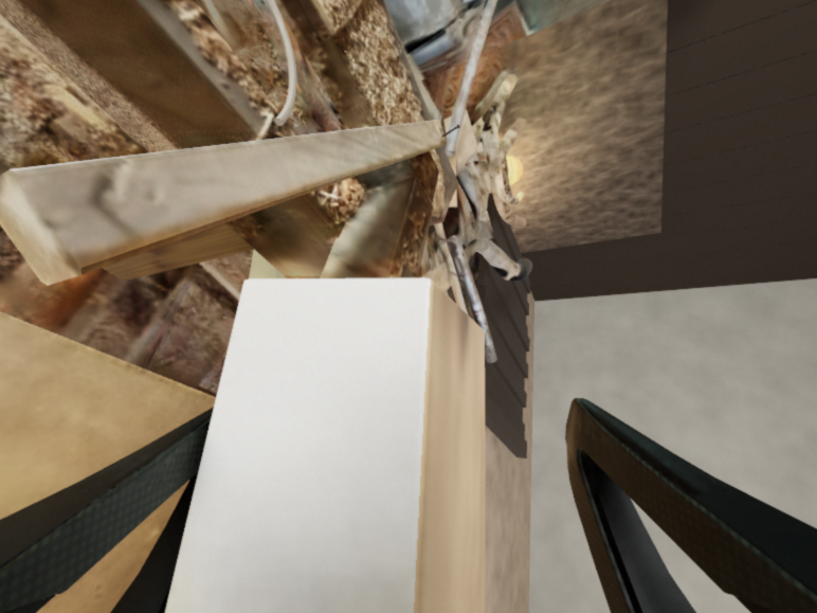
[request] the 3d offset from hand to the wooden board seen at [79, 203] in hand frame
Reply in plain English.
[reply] Along the gripper's own axes, the wooden board seen at [79, 203] is offset from the fingertips by 8.4 centimetres left, 5.4 centimetres up and 2.1 centimetres forward.
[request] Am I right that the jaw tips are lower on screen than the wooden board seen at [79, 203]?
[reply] Yes.
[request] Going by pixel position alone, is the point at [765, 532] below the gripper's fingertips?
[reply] Yes.
